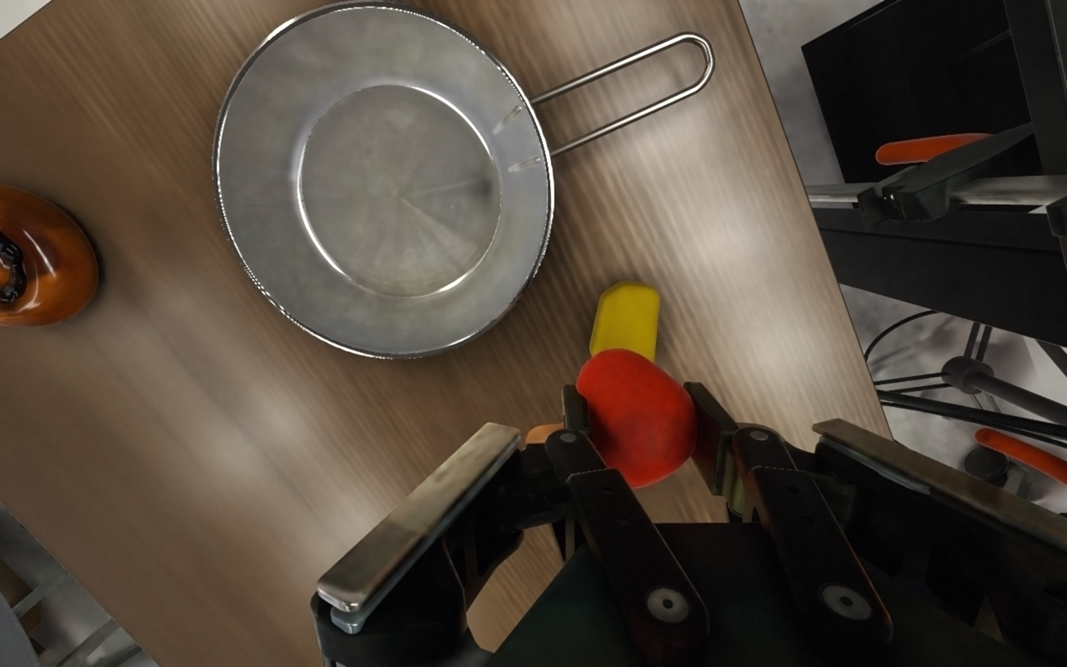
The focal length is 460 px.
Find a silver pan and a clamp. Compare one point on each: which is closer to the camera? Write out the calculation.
Silver pan: pixel (408, 190), depth ≈ 20.8 cm
Clamp: pixel (961, 183), depth ≈ 24.1 cm
Depths: 20.8 < 24.1
Closer to the camera: silver pan
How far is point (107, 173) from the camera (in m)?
0.210
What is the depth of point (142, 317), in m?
0.229
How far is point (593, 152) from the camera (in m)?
0.203
